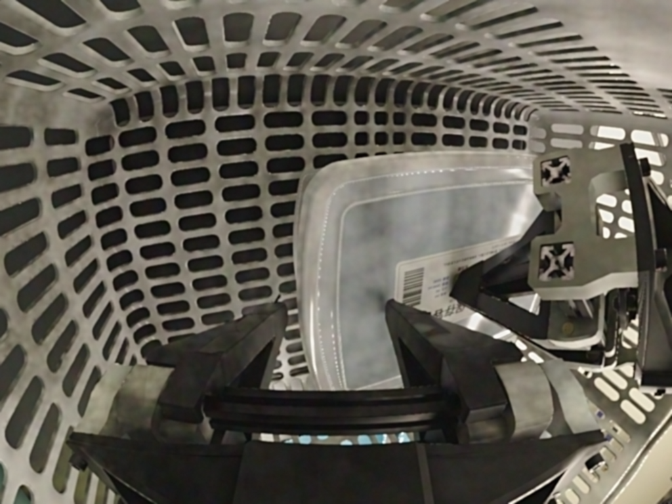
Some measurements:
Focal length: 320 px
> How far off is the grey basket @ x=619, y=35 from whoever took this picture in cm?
Looks like 5.9cm.
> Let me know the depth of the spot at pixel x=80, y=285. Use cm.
Looks like 17.3cm.
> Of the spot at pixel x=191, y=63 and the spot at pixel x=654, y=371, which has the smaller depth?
Looks like the spot at pixel x=654, y=371.
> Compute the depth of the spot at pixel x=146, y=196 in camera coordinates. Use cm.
16.5cm or so.
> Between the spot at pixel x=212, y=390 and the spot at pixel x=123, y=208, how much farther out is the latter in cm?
by 8.5cm
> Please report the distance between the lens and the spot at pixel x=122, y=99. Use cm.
Roughly 14.4cm.
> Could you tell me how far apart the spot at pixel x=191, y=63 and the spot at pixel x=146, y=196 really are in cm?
Somewhere around 8.8cm.
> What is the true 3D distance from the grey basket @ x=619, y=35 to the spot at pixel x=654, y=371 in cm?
Looks like 11.8cm.
